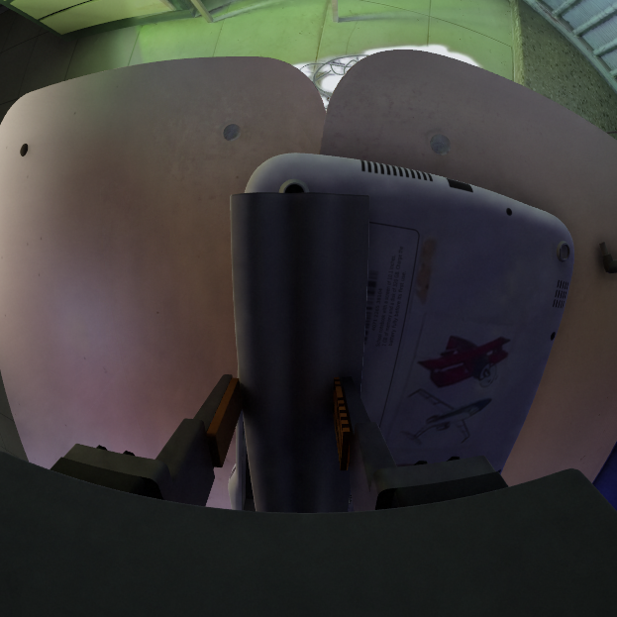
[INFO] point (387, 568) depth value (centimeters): 3.2
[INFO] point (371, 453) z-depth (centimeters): 7.2
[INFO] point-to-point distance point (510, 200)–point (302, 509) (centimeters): 19.7
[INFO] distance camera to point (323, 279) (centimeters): 10.9
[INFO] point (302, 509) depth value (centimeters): 13.9
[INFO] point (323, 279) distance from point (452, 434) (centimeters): 13.9
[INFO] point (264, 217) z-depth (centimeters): 10.1
